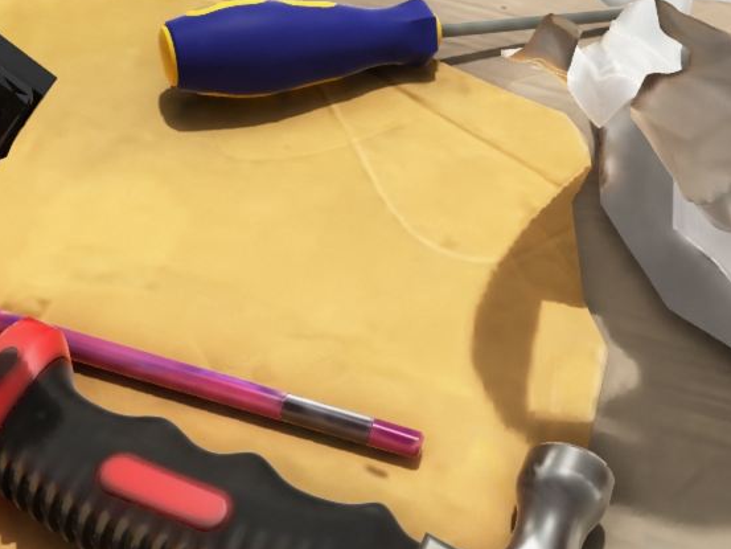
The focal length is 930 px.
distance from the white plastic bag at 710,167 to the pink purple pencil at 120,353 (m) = 0.177
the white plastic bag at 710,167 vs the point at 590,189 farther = point at 590,189
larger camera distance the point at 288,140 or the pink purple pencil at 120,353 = point at 288,140
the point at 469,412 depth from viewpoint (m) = 0.261
